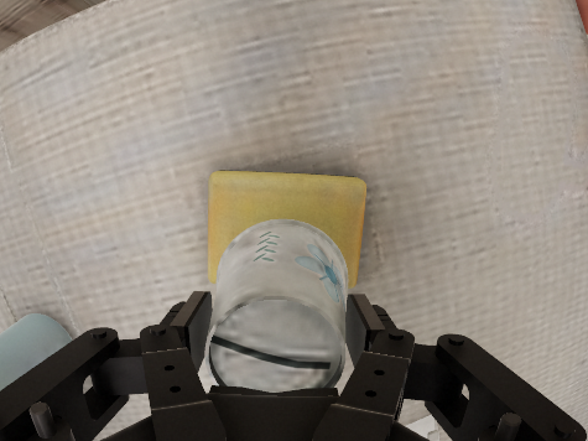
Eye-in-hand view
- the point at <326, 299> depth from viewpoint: 13.0 centimeters
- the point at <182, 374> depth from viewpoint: 7.6 centimeters
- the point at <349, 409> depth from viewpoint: 6.2 centimeters
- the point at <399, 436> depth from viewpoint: 6.4 centimeters
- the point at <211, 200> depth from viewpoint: 22.3 centimeters
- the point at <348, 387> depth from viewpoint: 7.3 centimeters
